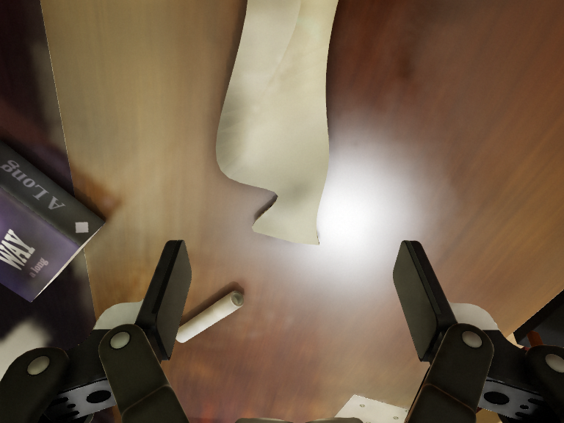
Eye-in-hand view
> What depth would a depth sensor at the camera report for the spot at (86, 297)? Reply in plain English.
Around 320 millimeters.
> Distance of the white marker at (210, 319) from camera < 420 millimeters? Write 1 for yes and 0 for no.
1
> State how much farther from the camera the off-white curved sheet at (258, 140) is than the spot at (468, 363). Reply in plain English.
It's 96 millimeters farther away.
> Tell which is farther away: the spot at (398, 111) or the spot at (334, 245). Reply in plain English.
The spot at (334, 245).
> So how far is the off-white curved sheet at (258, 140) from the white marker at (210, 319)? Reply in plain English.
Straight line: 167 millimeters.
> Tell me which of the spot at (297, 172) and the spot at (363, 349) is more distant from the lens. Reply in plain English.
Farther: the spot at (363, 349)
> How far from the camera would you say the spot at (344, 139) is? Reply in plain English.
186 millimeters.
